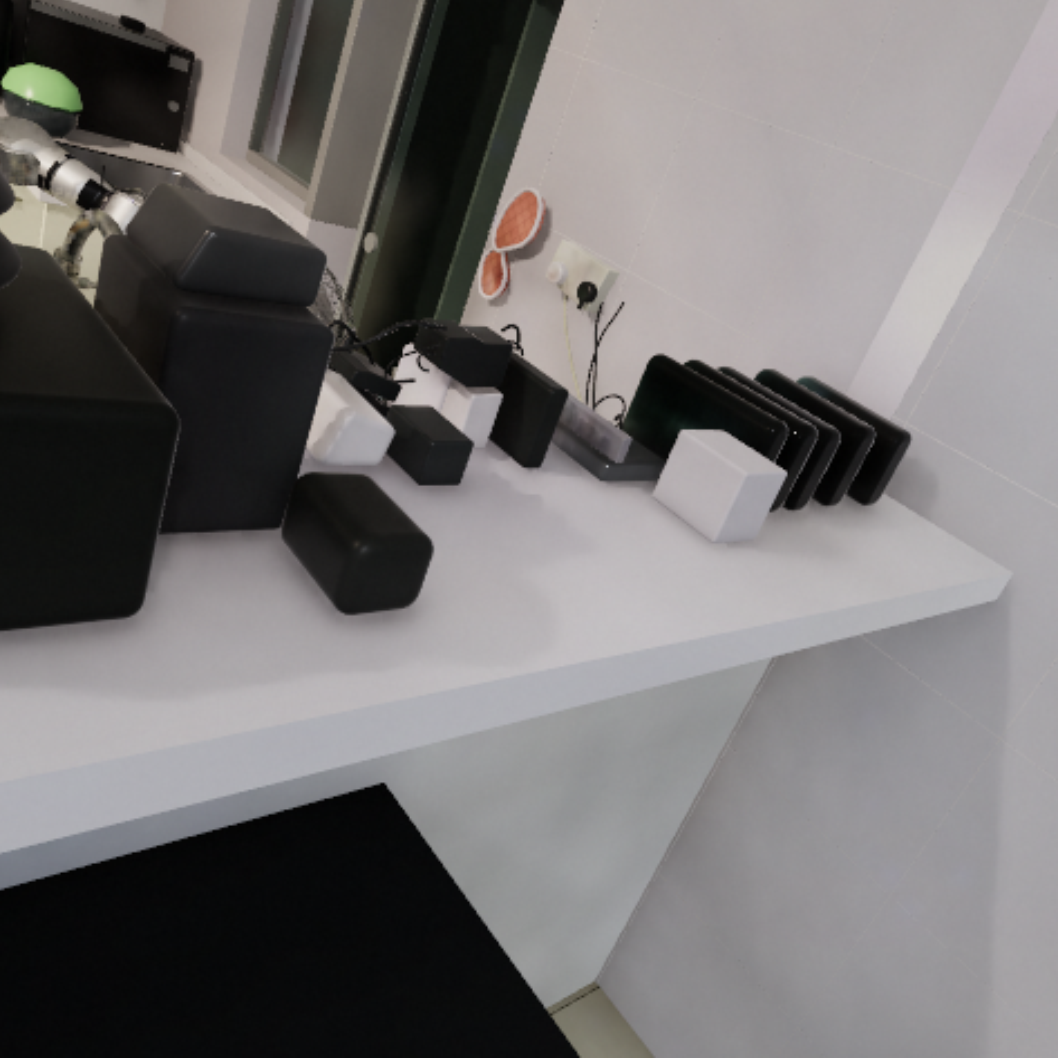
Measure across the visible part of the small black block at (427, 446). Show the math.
Actual span ≈ 8.4 cm
Opposite edges: (387, 413), (462, 476)
Span in pixels = √((462 - 387)² + (476 - 413)²) = 98 px
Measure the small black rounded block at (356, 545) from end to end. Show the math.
Actual span ≈ 10.5 cm
Opposite edges: (296, 481), (411, 604)
Span in pixels = √((411 - 296)² + (604 - 481)²) = 168 px
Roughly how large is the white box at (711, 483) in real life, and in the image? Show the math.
Actual span ≈ 11.1 cm
Opposite edges: (666, 461), (767, 512)
Span in pixels = √((767 - 666)² + (512 - 461)²) = 113 px
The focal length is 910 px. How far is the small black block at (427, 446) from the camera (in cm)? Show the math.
Distance = focal length · actual span / span in pixels = 910 · 8.4 / 98 = 78.0 cm
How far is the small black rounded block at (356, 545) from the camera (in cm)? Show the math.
Distance = focal length · actual span / span in pixels = 910 · 10.5 / 168 = 56.9 cm
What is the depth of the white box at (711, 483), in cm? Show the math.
Distance = focal length · actual span / span in pixels = 910 · 11.1 / 113 = 89.4 cm
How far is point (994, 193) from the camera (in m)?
1.166
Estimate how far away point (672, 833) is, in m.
1.560
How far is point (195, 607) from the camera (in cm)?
50.8
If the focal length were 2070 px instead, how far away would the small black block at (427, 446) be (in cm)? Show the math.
Distance = focal length · actual span / span in pixels = 2070 · 8.4 / 98 = 177.4 cm
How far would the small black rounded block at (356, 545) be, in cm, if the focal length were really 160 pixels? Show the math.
Distance = focal length · actual span / span in pixels = 160 · 10.5 / 168 = 10.0 cm
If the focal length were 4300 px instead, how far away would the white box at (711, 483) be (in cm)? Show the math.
Distance = focal length · actual span / span in pixels = 4300 · 11.1 / 113 = 422.4 cm
